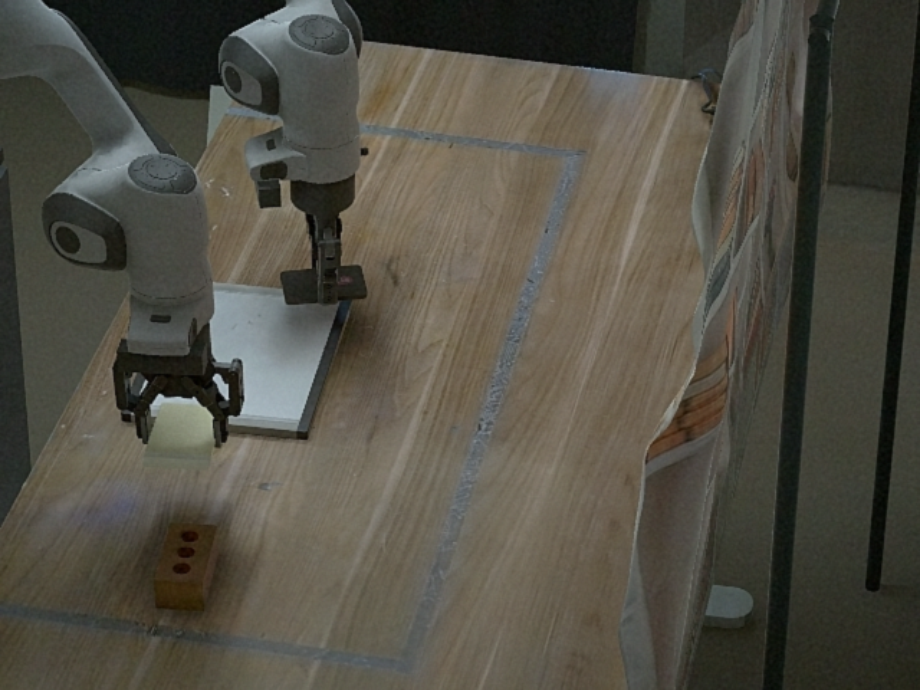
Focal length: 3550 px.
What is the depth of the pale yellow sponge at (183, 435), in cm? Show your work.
Physical span ≈ 6.8 cm
Edges: (151, 434), (214, 437)
Span in pixels = sqrt((214 - 151)^2 + (437 - 434)^2) = 63 px
Depth = focal length * physical span / span in pixels = 3550 * 6.8 / 63 = 383.2 cm
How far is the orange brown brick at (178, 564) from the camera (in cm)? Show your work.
Physical span ≈ 6.2 cm
Edges: (159, 559), (213, 573)
Span in pixels = sqrt((213 - 159)^2 + (573 - 559)^2) = 56 px
Depth = focal length * physical span / span in pixels = 3550 * 6.2 / 56 = 393.0 cm
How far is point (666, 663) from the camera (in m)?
3.479
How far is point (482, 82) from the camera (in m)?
4.642
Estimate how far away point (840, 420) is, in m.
5.509
